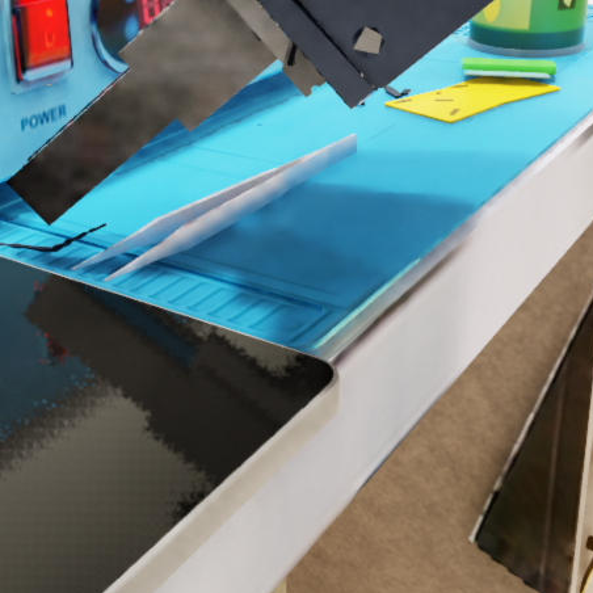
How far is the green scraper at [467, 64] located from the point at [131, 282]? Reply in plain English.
The actual distance between the green scraper at [467, 64] and the point at [131, 282] is close to 9.6 inches.
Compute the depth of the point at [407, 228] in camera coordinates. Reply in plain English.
The depth of the point at [407, 228] is 11.8 inches.
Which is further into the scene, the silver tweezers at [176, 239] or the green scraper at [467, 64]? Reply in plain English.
Depth comparison of the silver tweezers at [176, 239] and the green scraper at [467, 64]: the farther is the green scraper.
